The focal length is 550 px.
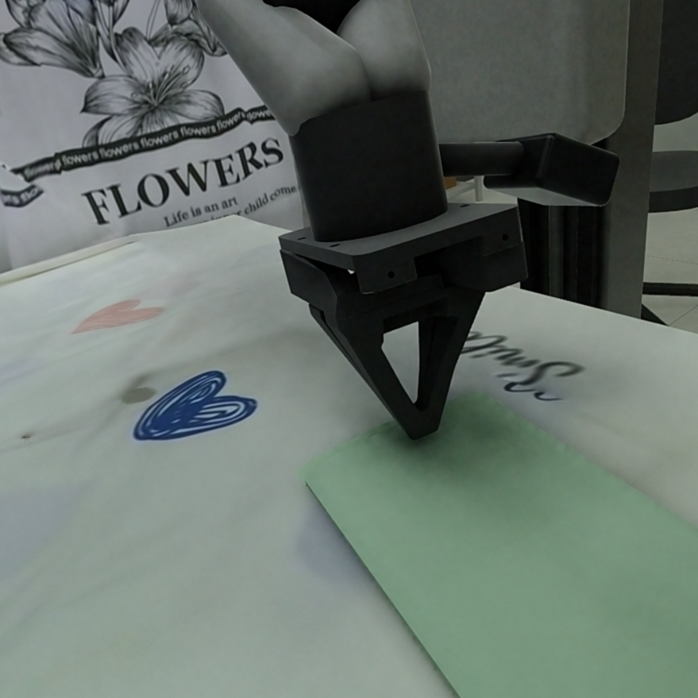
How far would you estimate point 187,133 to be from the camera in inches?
28.73

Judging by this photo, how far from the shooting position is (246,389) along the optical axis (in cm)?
35.9

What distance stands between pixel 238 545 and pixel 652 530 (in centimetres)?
16.2

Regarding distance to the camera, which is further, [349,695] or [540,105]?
[540,105]

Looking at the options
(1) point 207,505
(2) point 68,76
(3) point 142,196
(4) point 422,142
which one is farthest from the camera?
(3) point 142,196

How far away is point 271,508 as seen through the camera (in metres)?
0.259

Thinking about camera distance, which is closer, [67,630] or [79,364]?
[67,630]

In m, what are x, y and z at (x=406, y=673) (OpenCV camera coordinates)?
(0.019, 0.105, 0.183)

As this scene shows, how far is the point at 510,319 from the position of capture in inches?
15.07

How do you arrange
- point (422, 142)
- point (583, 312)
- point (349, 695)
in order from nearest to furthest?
point (349, 695), point (422, 142), point (583, 312)

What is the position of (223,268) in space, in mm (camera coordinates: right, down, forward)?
(-136, -88, 595)

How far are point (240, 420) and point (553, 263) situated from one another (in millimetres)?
426

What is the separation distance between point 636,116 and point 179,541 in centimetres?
56.2

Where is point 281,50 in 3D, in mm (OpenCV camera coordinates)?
(-24, -105, 192)

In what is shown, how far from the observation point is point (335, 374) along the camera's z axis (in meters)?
0.357

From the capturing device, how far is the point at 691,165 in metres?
1.547

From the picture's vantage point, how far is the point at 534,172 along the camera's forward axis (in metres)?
0.233

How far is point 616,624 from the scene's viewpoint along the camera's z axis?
0.178 metres

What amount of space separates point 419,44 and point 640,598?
205 mm

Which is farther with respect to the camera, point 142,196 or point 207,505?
point 142,196

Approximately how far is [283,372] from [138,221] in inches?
18.49

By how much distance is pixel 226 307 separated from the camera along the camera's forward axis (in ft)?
1.611

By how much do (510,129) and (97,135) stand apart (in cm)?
50.5
